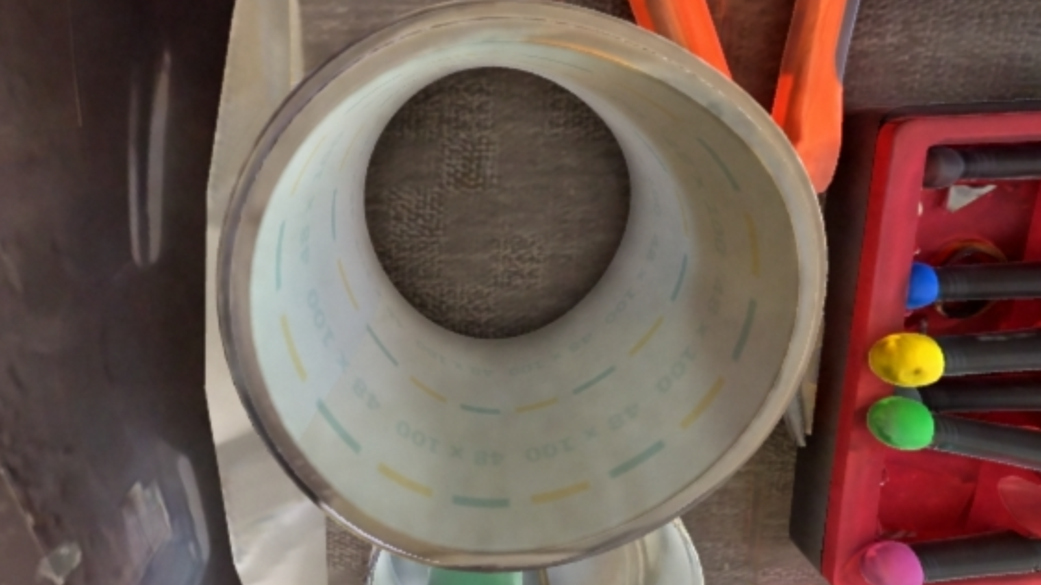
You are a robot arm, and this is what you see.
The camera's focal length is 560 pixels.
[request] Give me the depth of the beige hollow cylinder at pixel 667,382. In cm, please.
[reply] 10.7cm
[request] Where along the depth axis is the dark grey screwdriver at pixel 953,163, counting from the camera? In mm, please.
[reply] 133mm
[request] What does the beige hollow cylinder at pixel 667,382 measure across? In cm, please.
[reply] 8.6cm
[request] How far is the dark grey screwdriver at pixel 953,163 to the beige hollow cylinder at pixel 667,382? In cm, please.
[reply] 9.3cm
